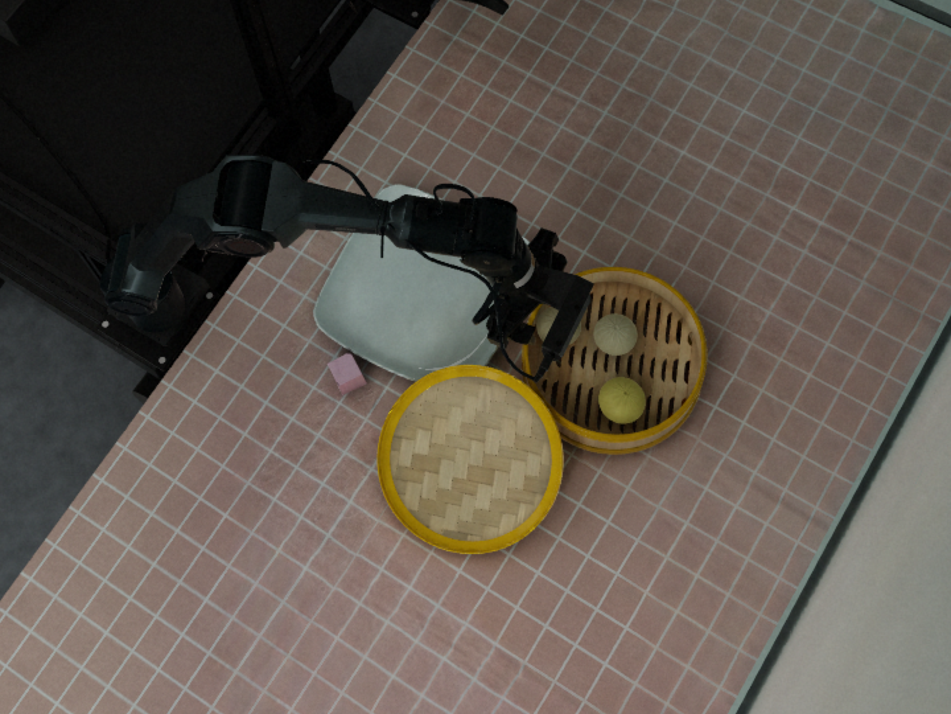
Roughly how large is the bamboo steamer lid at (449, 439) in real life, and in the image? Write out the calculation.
True size: about 22.2 cm
Edges: (403, 392), (536, 526)
Size in the image = sqrt((536 - 403)^2 + (526 - 392)^2) = 189 px
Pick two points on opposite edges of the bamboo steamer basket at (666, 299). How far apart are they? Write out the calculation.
True size: about 22.9 cm
Edges: (578, 448), (665, 281)
Size in the image = sqrt((665 - 578)^2 + (448 - 281)^2) = 188 px
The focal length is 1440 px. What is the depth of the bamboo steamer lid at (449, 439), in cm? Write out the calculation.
Distance = focal length * true size / size in the image = 1440 * 22.2 / 189 = 169.1 cm
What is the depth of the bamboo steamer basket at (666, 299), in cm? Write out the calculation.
Distance = focal length * true size / size in the image = 1440 * 22.9 / 188 = 175.4 cm
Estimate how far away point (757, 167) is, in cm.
188.3
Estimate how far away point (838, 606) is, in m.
1.314
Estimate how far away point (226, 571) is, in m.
1.730
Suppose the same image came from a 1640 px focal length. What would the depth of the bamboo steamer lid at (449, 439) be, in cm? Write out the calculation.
Distance = focal length * true size / size in the image = 1640 * 22.2 / 189 = 192.6 cm
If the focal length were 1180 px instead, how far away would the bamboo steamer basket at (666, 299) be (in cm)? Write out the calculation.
Distance = focal length * true size / size in the image = 1180 * 22.9 / 188 = 143.7 cm
